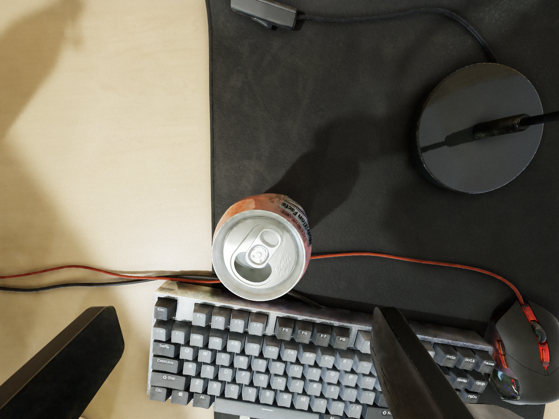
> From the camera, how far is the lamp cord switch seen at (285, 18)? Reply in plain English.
20 centimeters or so.
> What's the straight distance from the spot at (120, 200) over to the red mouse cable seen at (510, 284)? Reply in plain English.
Looks like 44 centimeters.
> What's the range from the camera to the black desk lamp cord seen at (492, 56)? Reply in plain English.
About 22 centimeters from the camera.
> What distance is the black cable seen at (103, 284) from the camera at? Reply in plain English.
The black cable seen at (103, 284) sits about 25 centimeters away.
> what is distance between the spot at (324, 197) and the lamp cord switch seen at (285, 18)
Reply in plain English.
roughly 17 centimeters
